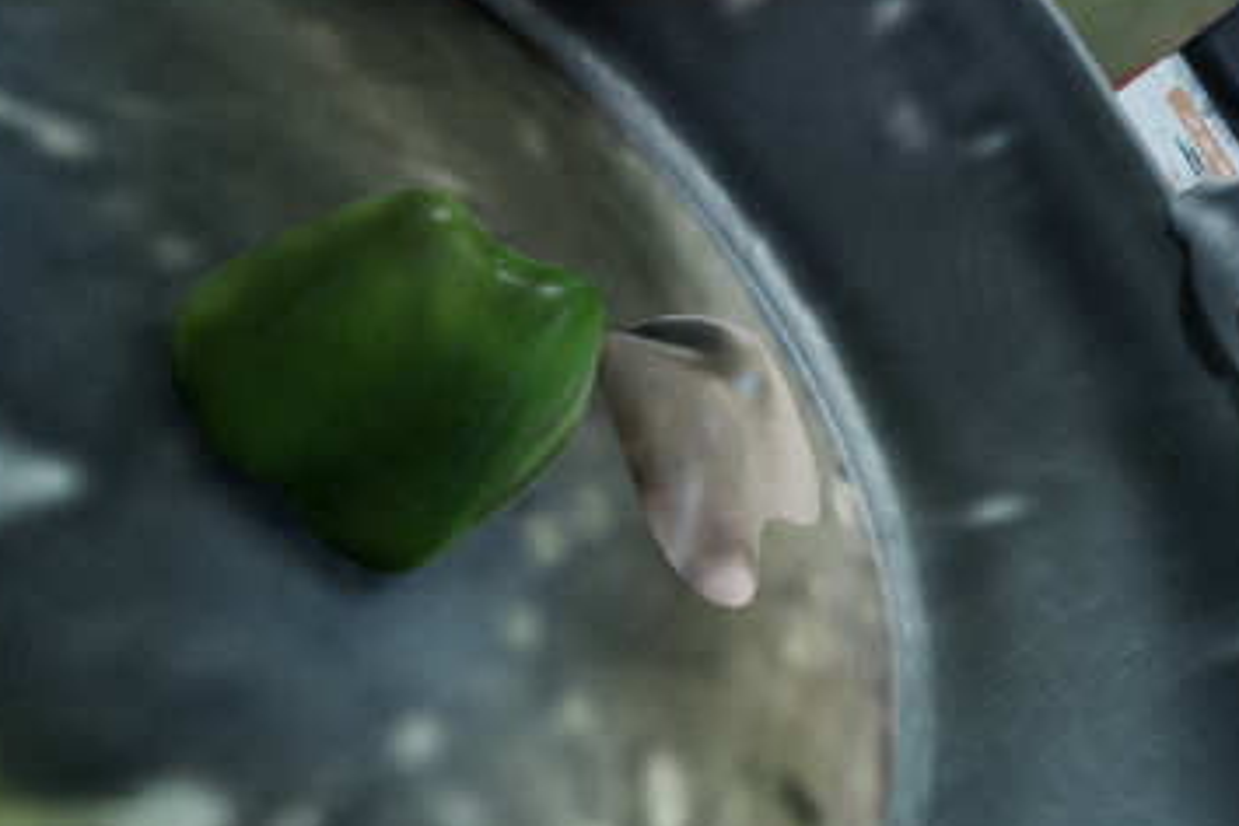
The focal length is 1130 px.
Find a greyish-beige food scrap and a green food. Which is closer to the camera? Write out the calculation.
Greyish-beige food scrap: pixel (708, 407), depth ≈ 13.7 cm
Green food: pixel (418, 344), depth ≈ 9.5 cm
Comparison: 9.5 < 13.7
Closer to the camera: green food
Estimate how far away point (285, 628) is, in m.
0.089
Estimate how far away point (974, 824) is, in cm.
12.6
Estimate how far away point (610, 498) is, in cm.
12.6
